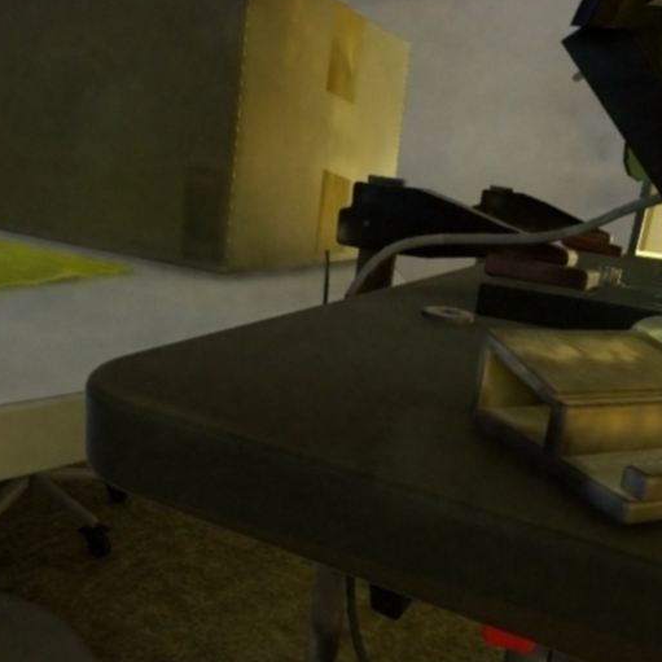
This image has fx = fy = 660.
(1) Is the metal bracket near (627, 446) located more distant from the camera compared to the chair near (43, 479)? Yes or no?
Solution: no
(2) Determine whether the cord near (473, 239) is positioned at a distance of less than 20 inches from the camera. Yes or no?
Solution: yes
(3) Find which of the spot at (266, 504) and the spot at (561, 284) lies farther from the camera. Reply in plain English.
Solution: The spot at (561, 284) is the more distant one.
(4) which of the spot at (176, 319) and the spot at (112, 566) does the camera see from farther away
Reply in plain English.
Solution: The more distant is the spot at (112, 566).
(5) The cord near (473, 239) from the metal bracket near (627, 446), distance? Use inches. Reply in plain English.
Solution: The distance is about 6.6 inches.
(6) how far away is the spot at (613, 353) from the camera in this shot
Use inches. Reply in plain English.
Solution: It's about 5.1 inches away.
